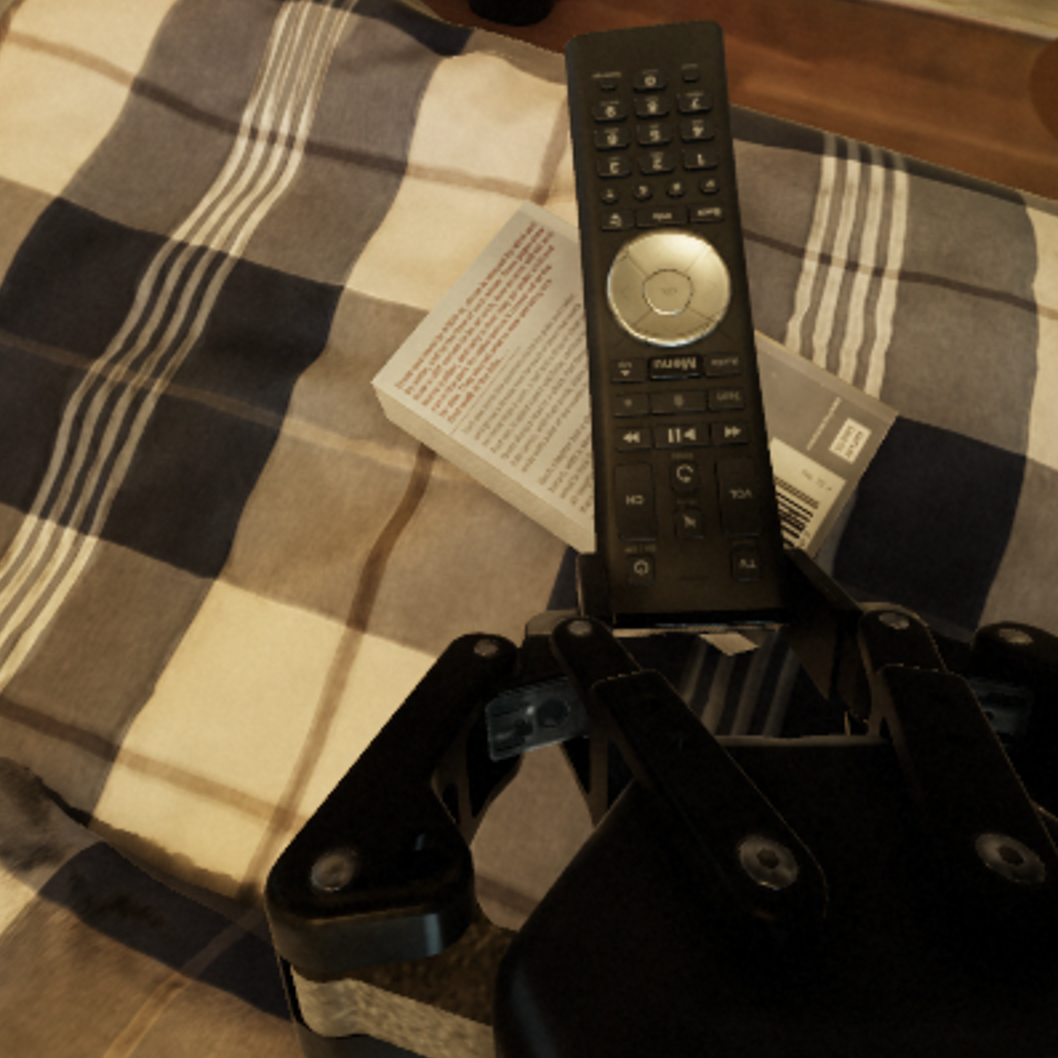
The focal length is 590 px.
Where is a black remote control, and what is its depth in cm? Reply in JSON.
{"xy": [678, 363], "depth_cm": 16.1}
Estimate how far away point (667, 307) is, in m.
0.166
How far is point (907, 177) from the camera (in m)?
0.297
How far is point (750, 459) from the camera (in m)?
0.154
